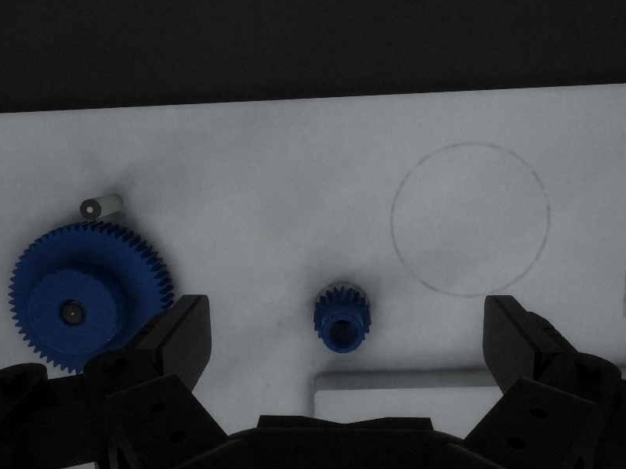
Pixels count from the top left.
pointing line of jaws within 3.9 cm of the small blue gear located at (349, 333)
(Y/N)
Y.
Is the large blue gear located at (110, 275) at a distance of less than 20 cm from the tips of the gripper fingers? (Y/N)
Y.
Pixel (443, 418) within 9.2 cm of the fingers' ends? (Y/N)
Y.
Compute the distance from the fingertips to pixel (25, 273).
approx 12.7 cm
Does the TCP fall short of the small blue gear located at (349, 333) after 1 cm along its heading? (Y/N)
Y.
